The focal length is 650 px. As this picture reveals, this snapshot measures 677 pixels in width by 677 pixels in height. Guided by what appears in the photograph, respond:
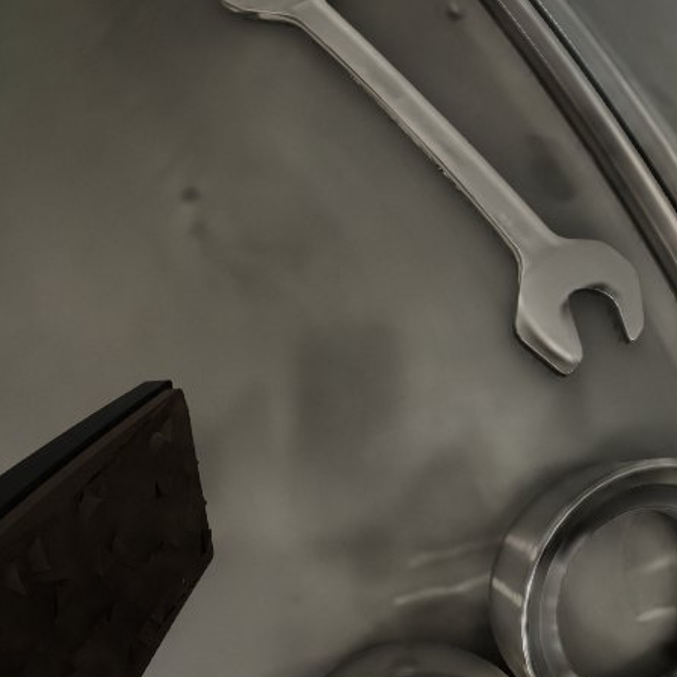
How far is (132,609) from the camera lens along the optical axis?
0.064 m

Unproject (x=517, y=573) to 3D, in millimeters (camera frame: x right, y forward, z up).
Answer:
(39, 134, -52)

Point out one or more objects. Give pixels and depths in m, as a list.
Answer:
- silver open-end wrench (541, 309): 0.175 m

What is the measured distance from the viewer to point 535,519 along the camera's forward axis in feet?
0.473

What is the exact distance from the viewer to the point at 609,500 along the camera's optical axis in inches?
5.45

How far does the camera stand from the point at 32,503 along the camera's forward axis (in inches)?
2.02

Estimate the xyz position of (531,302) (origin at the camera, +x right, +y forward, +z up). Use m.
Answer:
(0.053, 0.175, 0.011)

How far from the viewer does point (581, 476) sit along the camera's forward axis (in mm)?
149

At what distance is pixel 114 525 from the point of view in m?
0.063

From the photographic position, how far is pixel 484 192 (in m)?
0.184

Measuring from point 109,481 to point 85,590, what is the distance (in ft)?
0.037

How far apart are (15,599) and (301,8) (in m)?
0.204

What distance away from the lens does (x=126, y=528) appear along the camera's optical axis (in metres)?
0.065
